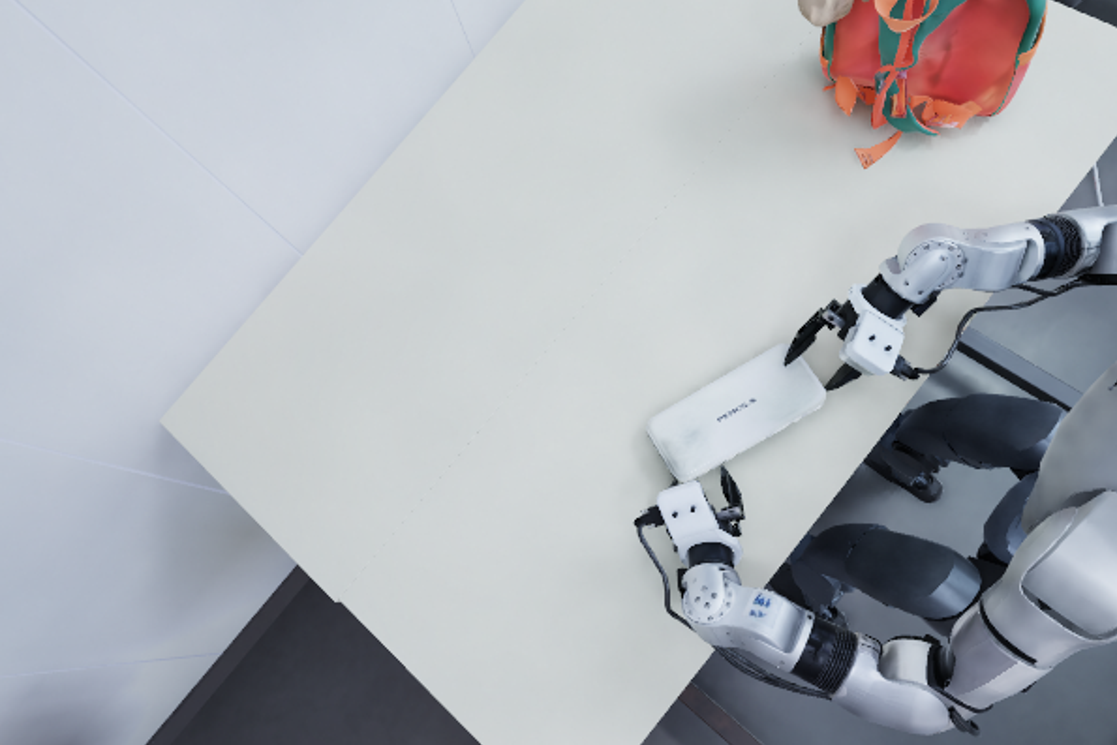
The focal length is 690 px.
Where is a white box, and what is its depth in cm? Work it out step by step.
Location: (686, 445)
Edge pixels: (660, 455), (810, 369)
Size in the image = √((810 - 660)² + (455 - 369)²) = 173 px
Physical size ≈ 20.2 cm
Distance from the camera = focal length × physical size / size in the image = 690 × 20.2 / 173 = 80.6 cm
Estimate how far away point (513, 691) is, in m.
0.827
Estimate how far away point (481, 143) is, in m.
1.025
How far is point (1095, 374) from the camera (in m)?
1.476
